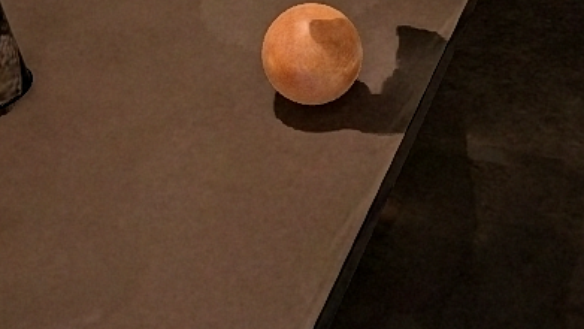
- depth at the orange @ <318, 65> (centimeters): 55.1
- farther item, the spot at pixel <32, 75> vs the spot at pixel <327, 71>: spot at pixel <32, 75>
- the orange @ <318, 65> to the spot at pixel <32, 75> straight line (centimeters): 31.0
- closer to camera (the spot at pixel <14, 66> vs the spot at pixel <317, 82>): spot at pixel <317, 82>
- distance the spot at pixel <14, 66> to the spot at pixel <323, 6> (centimeters): 29.9
